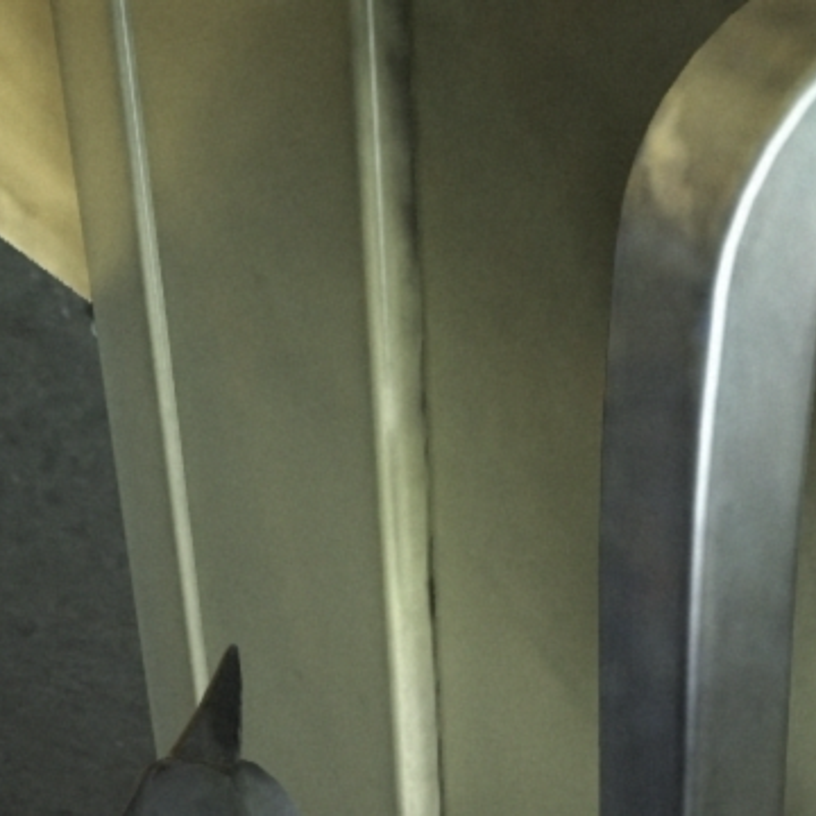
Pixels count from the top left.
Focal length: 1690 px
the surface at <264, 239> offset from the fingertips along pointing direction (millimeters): 121
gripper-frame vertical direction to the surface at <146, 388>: down
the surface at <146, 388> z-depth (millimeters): 280
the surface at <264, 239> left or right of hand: left
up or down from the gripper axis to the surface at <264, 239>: down
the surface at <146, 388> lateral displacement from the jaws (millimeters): 75 to the left
